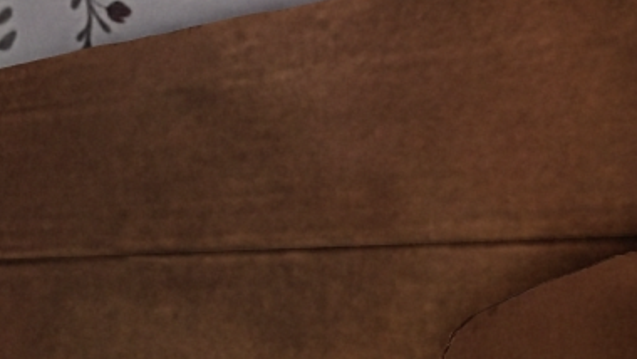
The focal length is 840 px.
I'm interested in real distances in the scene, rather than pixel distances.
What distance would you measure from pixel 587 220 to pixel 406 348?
0.126 ft

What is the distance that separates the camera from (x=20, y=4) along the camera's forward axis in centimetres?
20.7

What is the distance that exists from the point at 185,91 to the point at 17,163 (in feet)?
0.171

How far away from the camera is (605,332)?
0.124 meters

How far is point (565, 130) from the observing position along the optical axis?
15.0cm

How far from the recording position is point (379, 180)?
163mm

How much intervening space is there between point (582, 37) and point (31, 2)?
13.1cm

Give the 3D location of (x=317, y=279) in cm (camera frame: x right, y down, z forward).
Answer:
(0.0, 1.9, 16.5)

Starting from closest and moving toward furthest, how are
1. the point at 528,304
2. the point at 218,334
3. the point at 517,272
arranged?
the point at 528,304
the point at 517,272
the point at 218,334

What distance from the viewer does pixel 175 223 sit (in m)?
0.181

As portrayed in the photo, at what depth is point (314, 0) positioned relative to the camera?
0.577ft

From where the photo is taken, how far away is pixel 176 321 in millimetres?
177

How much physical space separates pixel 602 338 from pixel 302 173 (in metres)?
0.068

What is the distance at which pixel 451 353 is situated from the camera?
0.108 metres

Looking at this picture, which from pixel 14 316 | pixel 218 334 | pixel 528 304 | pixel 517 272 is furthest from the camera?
pixel 14 316

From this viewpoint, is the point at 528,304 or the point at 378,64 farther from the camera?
the point at 378,64

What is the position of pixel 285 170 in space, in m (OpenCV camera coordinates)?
(-0.007, -0.002, 0.172)

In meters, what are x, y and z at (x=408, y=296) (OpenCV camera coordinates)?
(0.016, 0.021, 0.157)

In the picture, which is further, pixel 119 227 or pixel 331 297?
pixel 119 227

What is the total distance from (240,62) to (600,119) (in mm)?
73

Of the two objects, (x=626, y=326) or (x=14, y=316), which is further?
(x=14, y=316)

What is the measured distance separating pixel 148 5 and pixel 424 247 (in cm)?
8.6

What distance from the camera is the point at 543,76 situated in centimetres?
15.3
